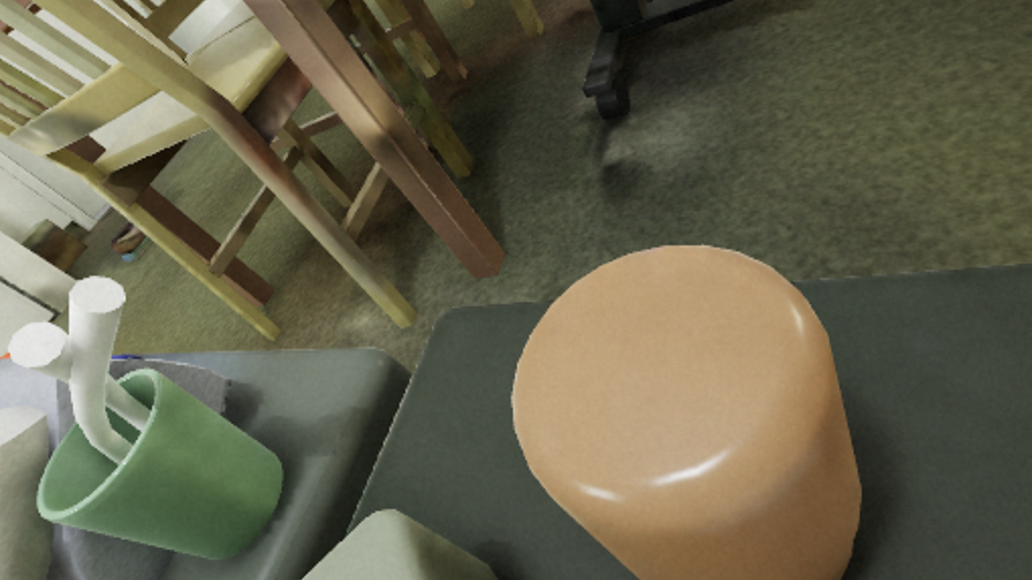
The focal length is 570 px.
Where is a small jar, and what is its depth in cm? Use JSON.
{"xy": [690, 355], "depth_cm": 9.7}
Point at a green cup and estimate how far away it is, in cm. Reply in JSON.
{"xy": [181, 443], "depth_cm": 20.7}
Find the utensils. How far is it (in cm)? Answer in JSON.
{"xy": [94, 301], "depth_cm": 16.7}
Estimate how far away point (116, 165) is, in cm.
94.6
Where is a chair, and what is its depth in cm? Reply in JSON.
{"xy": [262, 102], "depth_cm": 82.0}
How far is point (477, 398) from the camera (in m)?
0.224
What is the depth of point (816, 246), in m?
0.713
